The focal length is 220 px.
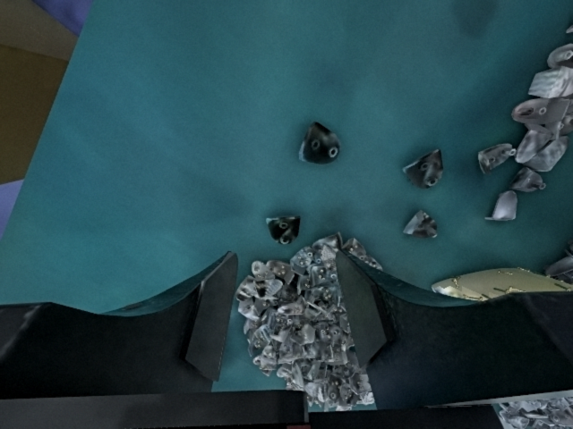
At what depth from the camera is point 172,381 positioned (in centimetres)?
7.1

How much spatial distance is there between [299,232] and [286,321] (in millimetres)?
96

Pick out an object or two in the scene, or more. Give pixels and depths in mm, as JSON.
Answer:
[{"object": "gray cap", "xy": [245, 307], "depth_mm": 227}]

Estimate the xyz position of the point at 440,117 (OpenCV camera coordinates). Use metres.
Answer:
(0.116, -0.073, 0.167)

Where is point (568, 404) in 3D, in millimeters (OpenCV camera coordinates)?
(365, 246, 289)

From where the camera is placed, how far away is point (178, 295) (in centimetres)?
8.4

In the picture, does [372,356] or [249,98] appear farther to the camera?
[249,98]

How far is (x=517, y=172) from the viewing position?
18.4cm

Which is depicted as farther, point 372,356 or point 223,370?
point 223,370

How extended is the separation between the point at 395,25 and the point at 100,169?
241 mm

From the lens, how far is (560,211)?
0.650 feet

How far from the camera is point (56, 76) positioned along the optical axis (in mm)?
582

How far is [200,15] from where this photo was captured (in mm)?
143

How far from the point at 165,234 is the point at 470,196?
272 millimetres

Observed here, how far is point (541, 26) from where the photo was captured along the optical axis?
0.479 feet

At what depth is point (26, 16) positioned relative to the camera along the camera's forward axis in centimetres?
61.1

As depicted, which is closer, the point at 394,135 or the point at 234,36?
the point at 234,36

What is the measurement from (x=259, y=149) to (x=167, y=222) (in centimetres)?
10.6
